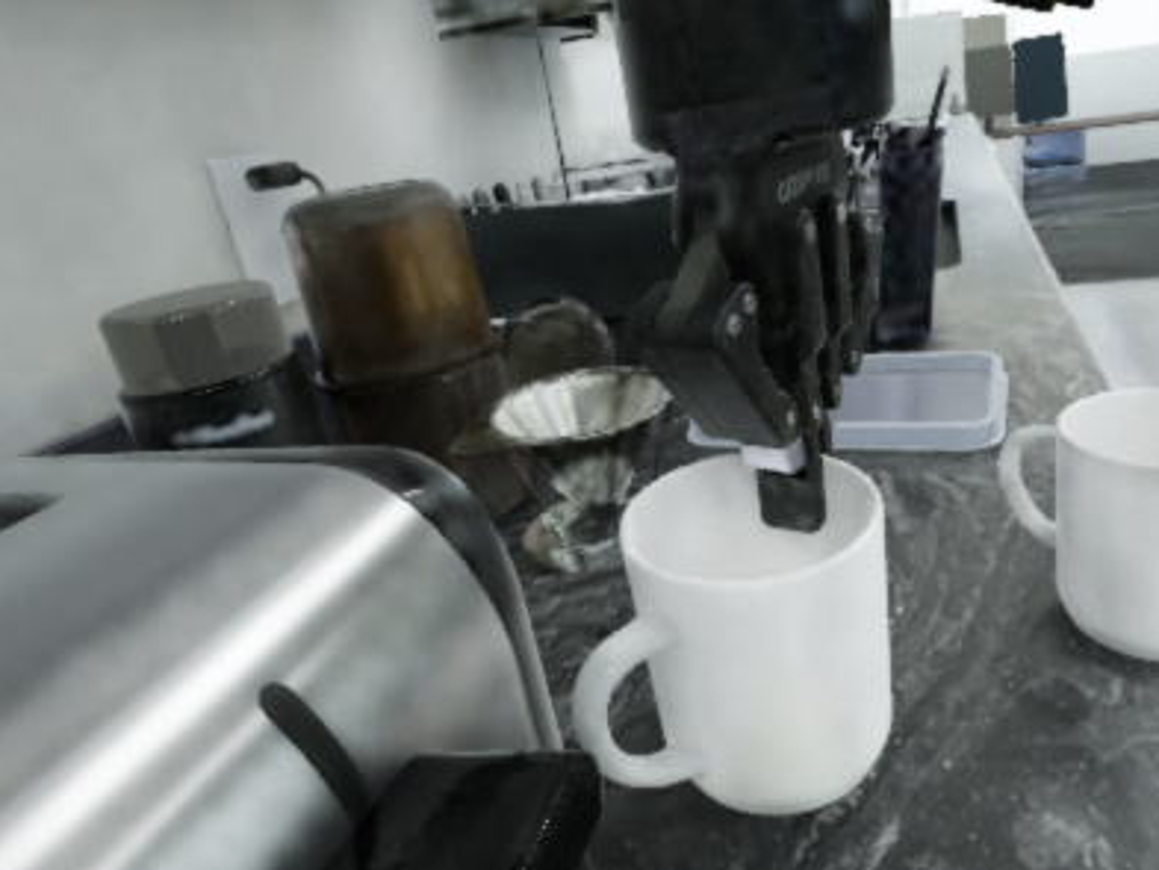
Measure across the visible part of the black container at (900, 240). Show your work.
Actual size ≈ 19.3 cm
Edges: (900, 127), (900, 341)
Size in pixels = 341 - 127 = 214 px
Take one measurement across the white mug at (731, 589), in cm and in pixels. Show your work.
Actual size ≈ 11.0 cm
Edges: (731, 454), (731, 807)
Size in pixels = 807 - 454 = 353 px
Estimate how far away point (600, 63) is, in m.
1.294
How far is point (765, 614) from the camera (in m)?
0.217
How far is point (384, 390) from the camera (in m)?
0.472
